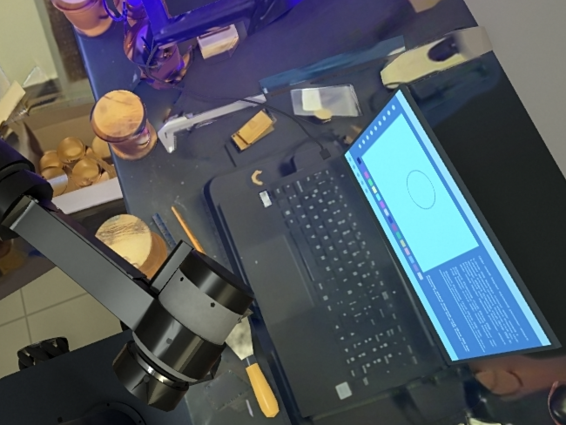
<question>For this image, determine the depth of the black laptop at <387, 237>. (Unit: meters) Digits only.</question>
<answer>0.843</answer>
<question>Given the spot at pixel <188, 59> and the machine at <254, 9>, return the one closer to the camera.</question>
<answer>machine at <254, 9></answer>
<question>how far away is the spot at pixel <373, 314> from the camera in this shot
(Unit: meters) Digits only.</question>
<answer>0.833</answer>
<question>Does the spot at pixel <301, 70> lie farther from the camera than the spot at pixel <366, 339>? Reply YES or NO.</question>
<answer>YES.</answer>
<question>What's the z-distance of the spot at pixel <278, 229> from the camera (meters)? Digits only.</question>
<answer>0.870</answer>
<question>From the camera, how far is the spot at pixel <12, 129> (meters)? Digits only.</question>
<answer>1.451</answer>
